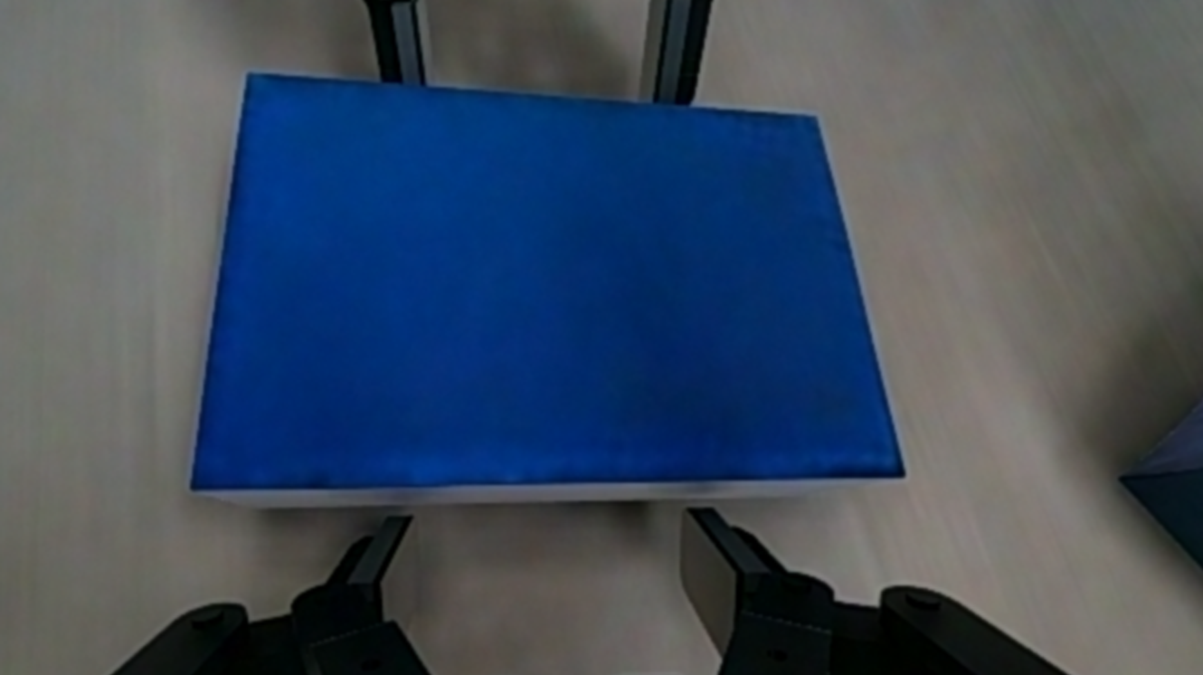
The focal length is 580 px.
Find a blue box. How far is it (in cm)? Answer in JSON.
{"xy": [412, 284], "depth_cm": 13.5}
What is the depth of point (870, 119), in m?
0.22
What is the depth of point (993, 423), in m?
0.19
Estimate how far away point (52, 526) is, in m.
0.15
